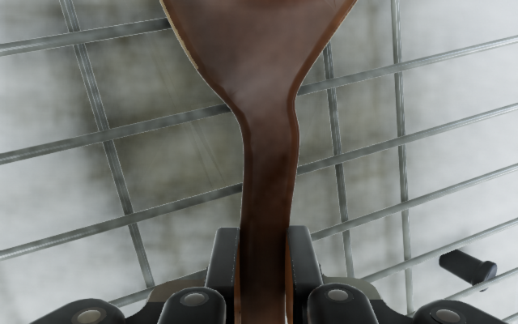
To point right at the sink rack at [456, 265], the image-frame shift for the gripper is down.
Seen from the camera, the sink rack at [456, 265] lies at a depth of 20.1 centimeters.
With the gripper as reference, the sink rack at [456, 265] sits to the right.
